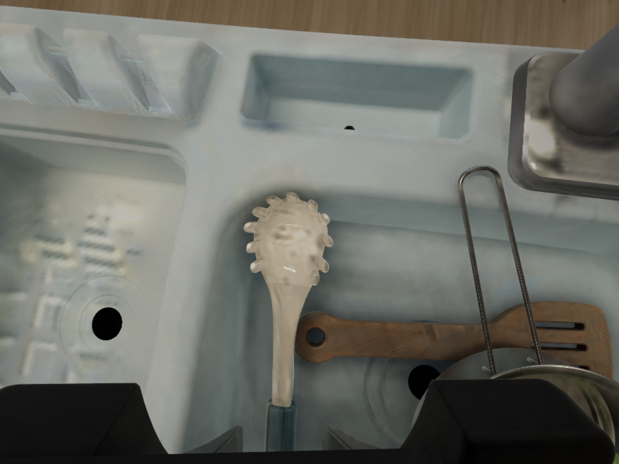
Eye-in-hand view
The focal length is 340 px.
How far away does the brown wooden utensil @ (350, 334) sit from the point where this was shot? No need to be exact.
~18 centimetres

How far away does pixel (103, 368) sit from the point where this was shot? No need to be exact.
~19 centimetres

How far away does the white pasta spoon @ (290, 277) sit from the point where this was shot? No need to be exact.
~16 centimetres

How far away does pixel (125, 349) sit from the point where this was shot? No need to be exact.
~19 centimetres

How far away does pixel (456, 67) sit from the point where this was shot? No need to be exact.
~14 centimetres

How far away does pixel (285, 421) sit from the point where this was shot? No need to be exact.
~16 centimetres

